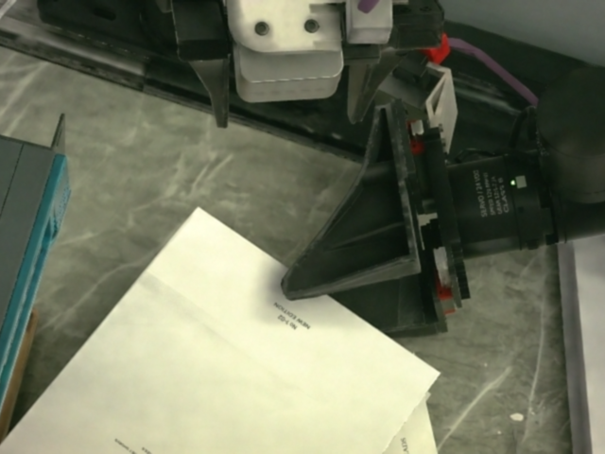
Is the spot at pixel (146, 85) at a shallower depth than the spot at pixel (154, 302)?
A) No
B) Yes
A)
Is the spot at pixel (25, 393) at a shallower depth than the spot at pixel (53, 189)?
A) Yes
B) No
B)
The spot at pixel (8, 76) — depth?
A) 0.662 meters
B) 0.393 meters
C) 1.116 meters
C)
Say the depth of the spot at pixel (140, 257).
A) 0.522 meters
B) 2.187 meters
C) 1.069 meters
D) 0.255 meters
C)
Could you estimate how far the spot at pixel (164, 231) is from the camera?
A) 1.078 meters
B) 0.554 meters
A)
Please estimate how far the spot at pixel (8, 76) lies from the spot at pixel (146, 85).
A) 0.157 meters
B) 0.091 meters
C) 0.053 meters
B)
